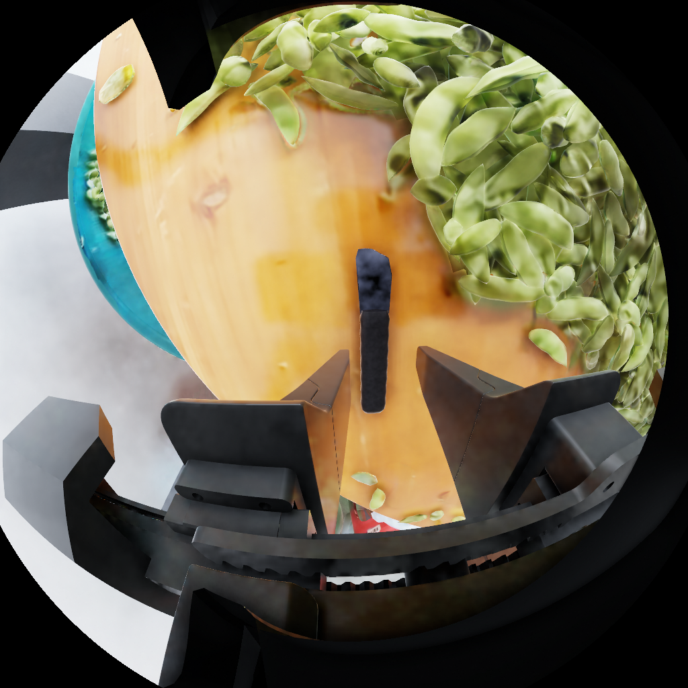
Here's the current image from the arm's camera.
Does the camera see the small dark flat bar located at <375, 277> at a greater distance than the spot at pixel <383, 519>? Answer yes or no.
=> no
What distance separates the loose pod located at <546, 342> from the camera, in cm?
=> about 12.6 centimetres
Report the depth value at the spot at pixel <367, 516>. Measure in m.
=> about 1.462 metres
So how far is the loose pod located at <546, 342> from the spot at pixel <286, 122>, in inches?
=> about 6.9 inches
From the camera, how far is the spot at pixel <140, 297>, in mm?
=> about 204 millimetres
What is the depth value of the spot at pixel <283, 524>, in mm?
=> about 39 millimetres
